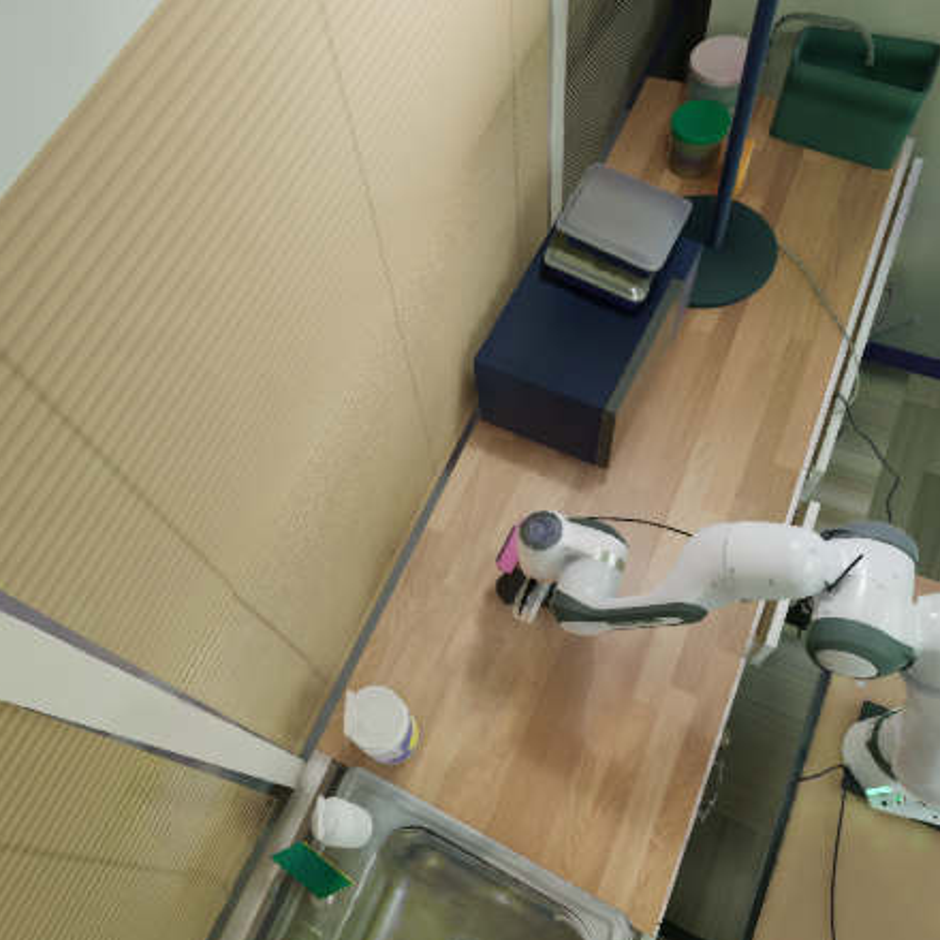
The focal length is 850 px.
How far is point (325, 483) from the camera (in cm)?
128.5
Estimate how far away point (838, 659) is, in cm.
106.7
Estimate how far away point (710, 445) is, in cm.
172.4
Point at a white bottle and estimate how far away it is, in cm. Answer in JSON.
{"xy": [355, 825], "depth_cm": 137.7}
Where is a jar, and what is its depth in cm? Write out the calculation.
Pixel: (691, 152)
Edges: (670, 136), (723, 142)
Apparent size = √((723 - 670)² + (142 - 136)²) = 53 px
True size ≈ 11.7 cm
Distance = focal length · true size / apparent size = 850 · 11.7 / 53 = 187.6 cm
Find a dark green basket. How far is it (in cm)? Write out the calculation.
Pixel: (827, 110)
Edges: (825, 153), (862, 26)
Apparent size = √((862 - 825)² + (153 - 26)²) = 132 px
True size ≈ 28.0 cm
Distance = focal length · true size / apparent size = 850 · 28.0 / 132 = 180.3 cm
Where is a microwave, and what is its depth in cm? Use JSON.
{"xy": [586, 372], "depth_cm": 157.3}
